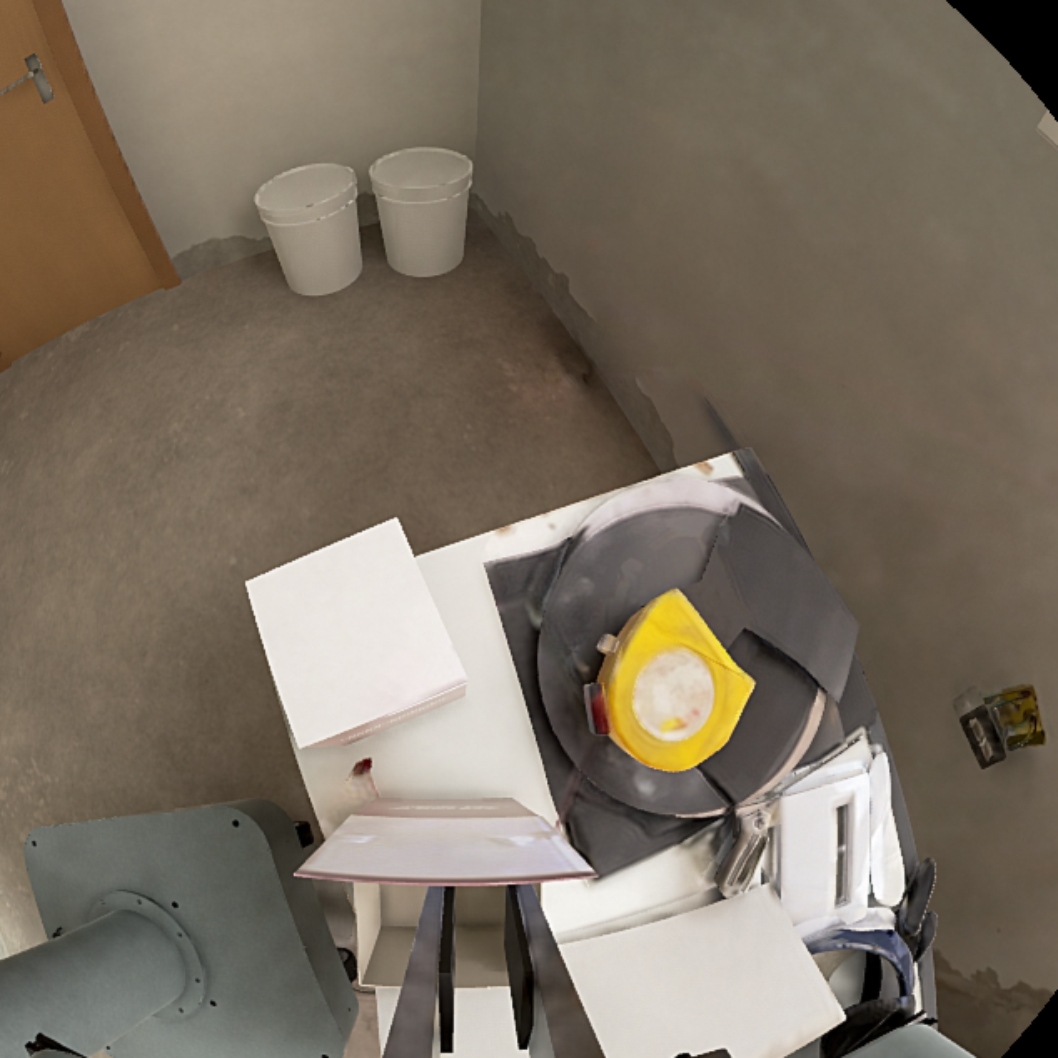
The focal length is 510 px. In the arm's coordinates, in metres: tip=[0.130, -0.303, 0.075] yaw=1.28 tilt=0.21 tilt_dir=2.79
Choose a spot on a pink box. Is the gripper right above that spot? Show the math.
Pink box: pixel (369, 606)
Where the gripper would land: (467, 825)
Offset right in the picture ~ -0.048 m
Offset up in the picture ~ 0.117 m
Picture right, in the arm's axes = (cos(yaw), sin(yaw)) = (cos(1.28), sin(1.28)) = (0.287, 0.958)
Picture up, in the arm's axes = (-sin(yaw), cos(yaw)) = (-0.958, 0.287)
Move = offset right * picture right + offset up * picture up = -0.048 * (0.287, 0.958) + 0.117 * (-0.958, 0.287) = (-0.126, -0.012) m
Goal = tip + move = (0.130, -0.303) + (-0.126, -0.012) = (0.004, -0.315) m
Distance to move = sqrt((-0.126)**2 + (-0.012)**2) = 0.127 m
Lined up (within 0.02 m)? 0.127 >= 0.02, so no
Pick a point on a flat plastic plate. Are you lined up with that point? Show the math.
Flat plastic plate: pixel (851, 755)
Where the gripper would land: (467, 825)
Offset right in the picture ~ 0.291 m
Offset up in the picture ~ 0.014 m
Picture right, in the arm's axes = (cos(yaw), sin(yaw)) = (cos(1.28), sin(1.28)) = (0.287, 0.958)
Picture up, in the arm's axes = (-sin(yaw), cos(yaw)) = (-0.958, 0.287)
Move = offset right * picture right + offset up * picture up = 0.291 * (0.287, 0.958) + 0.014 * (-0.958, 0.287) = (0.070, 0.283) m
Goal = tip + move = (0.130, -0.303) + (0.070, 0.283) = (0.200, -0.020) m
Distance to move = sqrt(0.070**2 + 0.283**2) = 0.292 m
Lined up (within 0.02 m)? 0.292 >= 0.02, so no
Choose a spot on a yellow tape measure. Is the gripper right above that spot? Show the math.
Yellow tape measure: pixel (643, 701)
Where the gripper would land: (467, 825)
Offset right in the picture ~ 0.094 m
Offset up in the picture ~ 0.072 m
Picture right, in the arm's axes = (cos(yaw), sin(yaw)) = (cos(1.28), sin(1.28)) = (0.287, 0.958)
Picture up, in the arm's axes = (-sin(yaw), cos(yaw)) = (-0.958, 0.287)
Move = offset right * picture right + offset up * picture up = 0.094 * (0.287, 0.958) + 0.072 * (-0.958, 0.287) = (-0.042, 0.111) m
Goal = tip + move = (0.130, -0.303) + (-0.042, 0.111) = (0.088, -0.192) m
Distance to move = sqrt((-0.042)**2 + 0.111**2) = 0.119 m
Lined up (within 0.02 m)? 0.119 >= 0.02, so no
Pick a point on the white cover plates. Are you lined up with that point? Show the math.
White cover plates: pixel (810, 860)
Where the gripper would land: (467, 825)
Offset right in the picture ~ 0.240 m
Offset up in the picture ~ -0.056 m
Picture right, in the arm's axes = (cos(yaw), sin(yaw)) = (cos(1.28), sin(1.28)) = (0.287, 0.958)
Picture up, in the arm's axes = (-sin(yaw), cos(yaw)) = (-0.958, 0.287)
Move = offset right * picture right + offset up * picture up = 0.240 * (0.287, 0.958) + (-0.056) * (-0.958, 0.287) = (0.123, 0.214) m
Goal = tip + move = (0.130, -0.303) + (0.123, 0.214) = (0.253, -0.089) m
Distance to move = sqrt(0.123**2 + 0.214**2) = 0.247 m
Lined up (within 0.02 m)? 0.247 >= 0.02, so no
